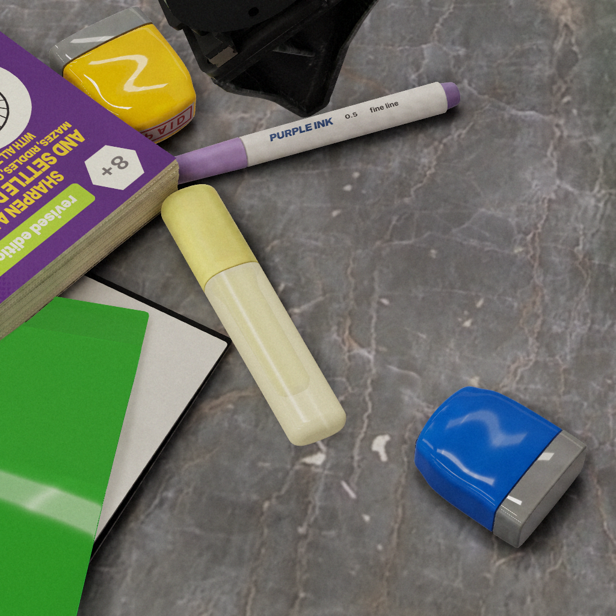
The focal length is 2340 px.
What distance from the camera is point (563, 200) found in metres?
0.935

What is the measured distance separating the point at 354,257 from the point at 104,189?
102 millimetres

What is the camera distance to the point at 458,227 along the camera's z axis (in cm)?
92.6

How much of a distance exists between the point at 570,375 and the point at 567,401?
0.039 feet

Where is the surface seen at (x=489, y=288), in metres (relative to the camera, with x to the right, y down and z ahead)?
(0.071, -0.008, 0.910)

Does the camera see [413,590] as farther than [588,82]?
No

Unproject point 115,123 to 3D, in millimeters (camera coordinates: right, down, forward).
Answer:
(-75, -72, 913)

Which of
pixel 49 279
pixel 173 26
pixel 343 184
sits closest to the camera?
pixel 173 26

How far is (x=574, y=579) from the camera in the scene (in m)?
0.843

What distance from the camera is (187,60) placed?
0.966 metres

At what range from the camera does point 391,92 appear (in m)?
0.961

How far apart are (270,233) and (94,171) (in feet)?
0.244

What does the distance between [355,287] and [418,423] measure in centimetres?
6.5

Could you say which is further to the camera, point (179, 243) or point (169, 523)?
point (179, 243)

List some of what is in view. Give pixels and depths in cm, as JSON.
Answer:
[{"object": "yellow marker", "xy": [256, 310], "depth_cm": 88.0}, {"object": "white pen", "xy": [282, 142], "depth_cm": 93.0}]

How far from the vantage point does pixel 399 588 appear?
83.7 centimetres

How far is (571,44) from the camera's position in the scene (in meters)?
0.980

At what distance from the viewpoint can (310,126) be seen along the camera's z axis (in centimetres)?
93.4
